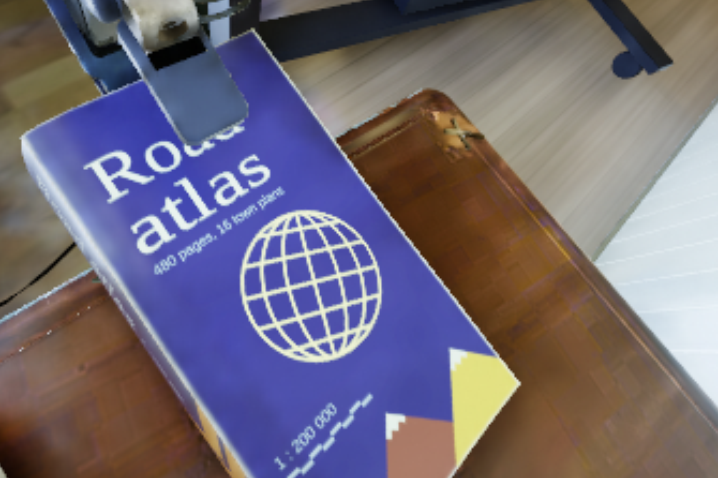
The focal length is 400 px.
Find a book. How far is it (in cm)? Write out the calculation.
Pixel: (264, 294)
Opposite edges: (168, 383), (398, 227)
Span in the image = sqrt((398 - 168)^2 + (383 - 227)^2) = 278 px
Real span ≈ 10.6 cm
Depth = focal length * real span / span in the image = 400 * 10.6 / 278 = 15.3 cm
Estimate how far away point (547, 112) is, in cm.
98.3
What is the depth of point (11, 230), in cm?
64.5
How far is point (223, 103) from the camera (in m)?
0.115
